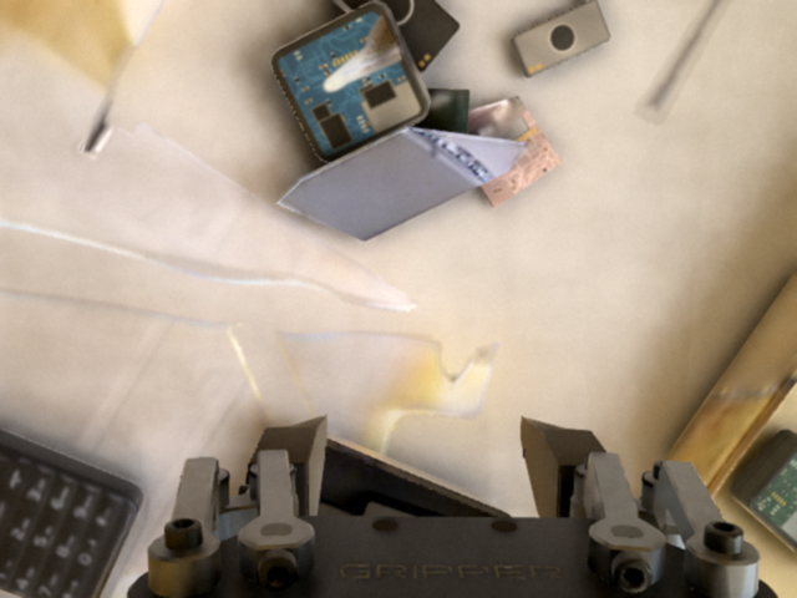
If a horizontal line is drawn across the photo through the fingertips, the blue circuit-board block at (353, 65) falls above it.
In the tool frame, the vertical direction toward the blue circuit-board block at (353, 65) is up.
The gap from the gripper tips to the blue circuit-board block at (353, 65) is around 110 mm.
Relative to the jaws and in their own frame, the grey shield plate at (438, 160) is 7 mm right, 73 mm up and 48 mm forward.
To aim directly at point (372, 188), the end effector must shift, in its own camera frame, up.
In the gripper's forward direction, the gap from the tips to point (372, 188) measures 46 mm.
